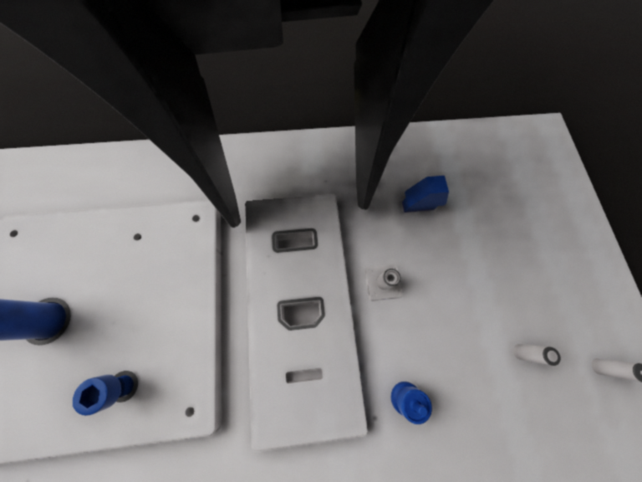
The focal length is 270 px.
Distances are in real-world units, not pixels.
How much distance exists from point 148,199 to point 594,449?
0.842ft

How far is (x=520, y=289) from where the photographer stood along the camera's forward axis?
14.7cm

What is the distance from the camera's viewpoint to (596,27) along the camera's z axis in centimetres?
21.8

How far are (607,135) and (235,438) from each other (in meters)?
0.293

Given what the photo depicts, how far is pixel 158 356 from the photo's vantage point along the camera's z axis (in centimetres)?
12.4

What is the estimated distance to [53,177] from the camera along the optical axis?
15.6 cm

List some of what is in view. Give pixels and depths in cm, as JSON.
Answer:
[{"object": "small blue connector block", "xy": [435, 186], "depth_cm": 13.4}, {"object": "small blue stepped cylinder", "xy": [405, 397], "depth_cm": 11.6}, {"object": "small blue fastener", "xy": [100, 387], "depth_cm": 10.2}, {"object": "blue cylinder peg", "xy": [22, 325], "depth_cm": 10.9}]

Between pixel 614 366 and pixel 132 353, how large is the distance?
22.3cm

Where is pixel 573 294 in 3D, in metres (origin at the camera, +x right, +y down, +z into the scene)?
(0.136, 0.029, 0.147)

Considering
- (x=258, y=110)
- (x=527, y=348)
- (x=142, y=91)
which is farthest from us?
(x=258, y=110)

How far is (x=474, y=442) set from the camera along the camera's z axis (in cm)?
12.5

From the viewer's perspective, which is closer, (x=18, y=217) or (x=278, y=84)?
(x=18, y=217)

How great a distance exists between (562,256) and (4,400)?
0.281 metres

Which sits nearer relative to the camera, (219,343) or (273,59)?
(219,343)

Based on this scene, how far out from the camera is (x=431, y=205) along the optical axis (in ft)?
0.483

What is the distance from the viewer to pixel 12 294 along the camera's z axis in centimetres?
12.9

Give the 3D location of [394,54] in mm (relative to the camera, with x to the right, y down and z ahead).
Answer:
(22, -56, 82)

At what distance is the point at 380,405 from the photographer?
0.128 metres
